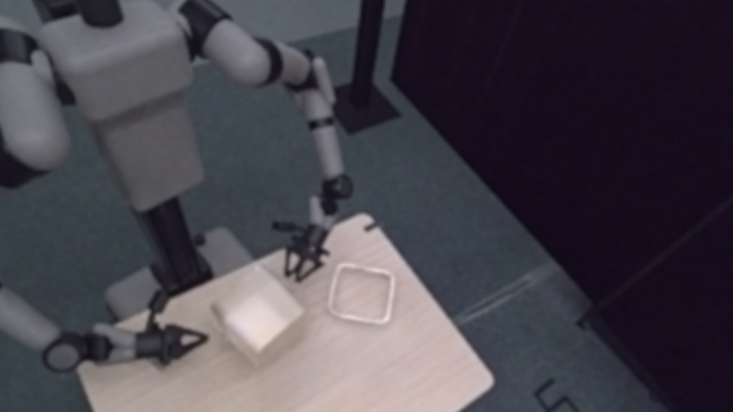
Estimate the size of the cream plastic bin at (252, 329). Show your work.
Physical size ≈ 15.6 cm
Edge pixels: (239, 348), (293, 298)
Size in the image = √((293 − 239)² + (348 − 298)²) = 74 px
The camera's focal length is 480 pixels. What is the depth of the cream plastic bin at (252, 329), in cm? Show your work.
Distance from the camera = focal length × physical size / size in the image = 480 × 15.6 / 74 = 101.2 cm
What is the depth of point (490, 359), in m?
1.899
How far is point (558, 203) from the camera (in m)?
2.043
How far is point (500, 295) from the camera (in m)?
2.065
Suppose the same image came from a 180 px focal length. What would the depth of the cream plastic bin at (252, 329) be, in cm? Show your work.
Distance from the camera = focal length × physical size / size in the image = 180 × 15.6 / 74 = 37.9 cm
